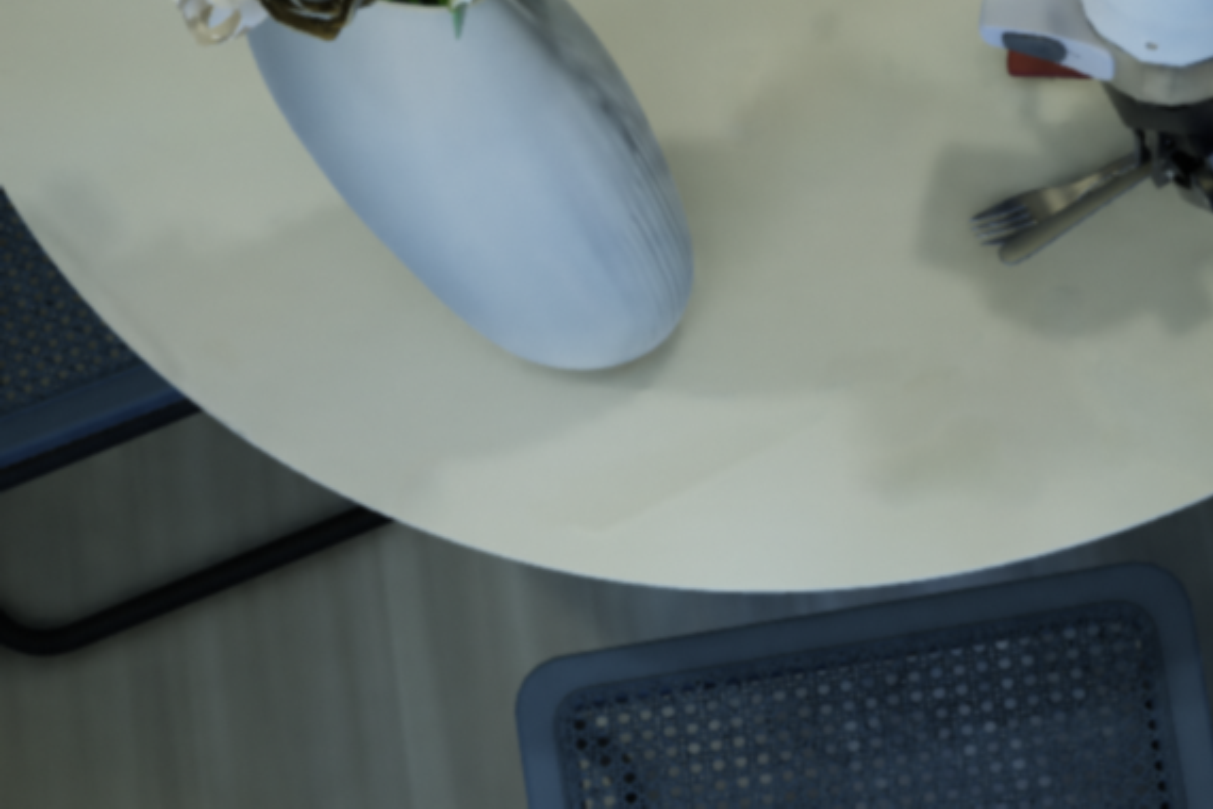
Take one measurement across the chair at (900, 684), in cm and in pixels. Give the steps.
Physical span ≈ 44.7 cm
Edge pixels: (521, 684), (1206, 684)
Span in pixels = 1206 − 521 = 685 px
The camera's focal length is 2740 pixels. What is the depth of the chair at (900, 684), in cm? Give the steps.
Distance from the camera = focal length × physical span ÷ span in pixels = 2740 × 44.7 ÷ 685 = 178.8 cm
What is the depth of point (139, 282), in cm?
160.1
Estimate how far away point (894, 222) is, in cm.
153.9
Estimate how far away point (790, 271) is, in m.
1.541
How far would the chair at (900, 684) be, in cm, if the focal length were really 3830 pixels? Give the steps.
Distance from the camera = focal length × physical span ÷ span in pixels = 3830 × 44.7 ÷ 685 = 249.9 cm
